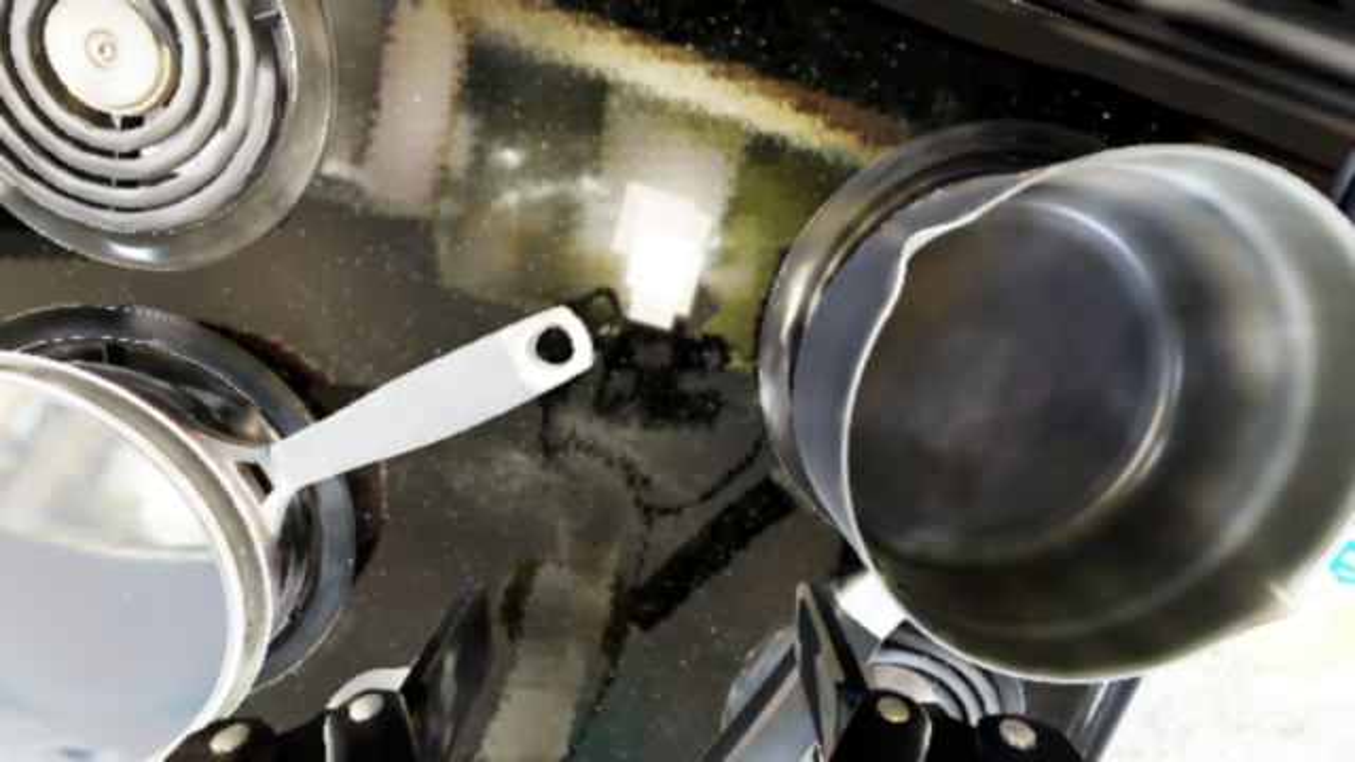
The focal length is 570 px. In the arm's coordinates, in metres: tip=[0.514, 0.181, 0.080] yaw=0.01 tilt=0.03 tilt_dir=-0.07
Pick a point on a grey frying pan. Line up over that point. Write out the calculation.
Grey frying pan: pixel (401, 403)
Where the gripper would land: (653, 424)
Error right in the image ≈ -0.094 m
Error up in the image ≈ 0.036 m
Image right, in the arm's axes = (cos(yaw), sin(yaw)) = (cos(0.01), sin(0.01)) = (1.000, 0.010)
Image up, in the arm's axes = (-sin(yaw), cos(yaw)) = (-0.010, 1.000)
Move = error right × image right + error up × image up = -0.094 × (1.000, 0.010) + 0.036 × (-0.010, 1.000) = (-0.094, 0.035) m
Goal = tip + move = (0.514, 0.181) + (-0.094, 0.035) = (0.420, 0.216) m
Distance to move = √((-0.094)² + 0.035²) = 0.100 m
Lined up already (within 0.02 m)? 0.100 ≥ 0.02, so no
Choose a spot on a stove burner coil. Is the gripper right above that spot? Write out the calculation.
Stove burner coil: pixel (113, 37)
Where the gripper would land: (653, 424)
Error right in the image ≈ -0.238 m
Error up in the image ≈ 0.185 m
Image right, in the arm's axes = (cos(yaw), sin(yaw)) = (cos(0.01), sin(0.01)) = (1.000, 0.010)
Image up, in the arm's axes = (-sin(yaw), cos(yaw)) = (-0.010, 1.000)
Move = error right × image right + error up × image up = -0.238 × (1.000, 0.010) + 0.185 × (-0.010, 1.000) = (-0.240, 0.183) m
Goal = tip + move = (0.514, 0.181) + (-0.240, 0.183) = (0.274, 0.364) m
Distance to move = √((-0.240)² + 0.183²) = 0.302 m
Lined up (within 0.02 m)? 0.302 ≥ 0.02, so no
